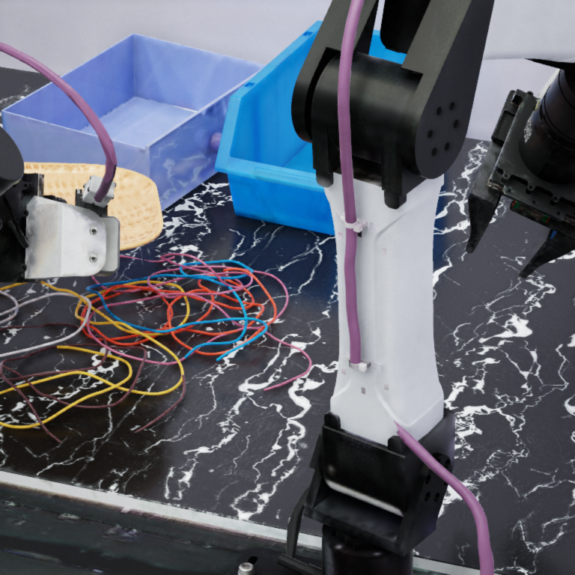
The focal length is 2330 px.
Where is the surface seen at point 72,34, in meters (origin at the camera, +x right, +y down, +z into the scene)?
(-0.224, -0.264, 2.433)

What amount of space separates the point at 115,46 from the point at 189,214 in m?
0.26

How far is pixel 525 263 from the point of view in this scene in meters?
1.79

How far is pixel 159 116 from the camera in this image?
2344mm

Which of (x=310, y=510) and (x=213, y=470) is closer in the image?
(x=310, y=510)

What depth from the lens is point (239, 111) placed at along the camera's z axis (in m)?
2.12

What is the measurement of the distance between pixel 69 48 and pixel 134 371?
0.63 m

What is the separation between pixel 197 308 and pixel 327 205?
0.568 feet

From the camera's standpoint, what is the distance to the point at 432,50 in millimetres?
1393

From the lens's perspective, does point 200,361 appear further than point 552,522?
Yes

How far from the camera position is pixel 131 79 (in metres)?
2.37

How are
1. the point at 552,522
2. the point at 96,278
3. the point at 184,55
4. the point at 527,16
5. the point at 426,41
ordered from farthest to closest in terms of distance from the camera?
the point at 184,55
the point at 96,278
the point at 552,522
the point at 527,16
the point at 426,41

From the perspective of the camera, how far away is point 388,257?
4.756 feet

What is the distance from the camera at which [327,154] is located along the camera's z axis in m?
1.43

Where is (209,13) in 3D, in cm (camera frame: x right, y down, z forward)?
(-8.0, -27.8, 236.9)

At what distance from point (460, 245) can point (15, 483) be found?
0.52 metres

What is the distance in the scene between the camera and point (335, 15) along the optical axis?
56.35 inches
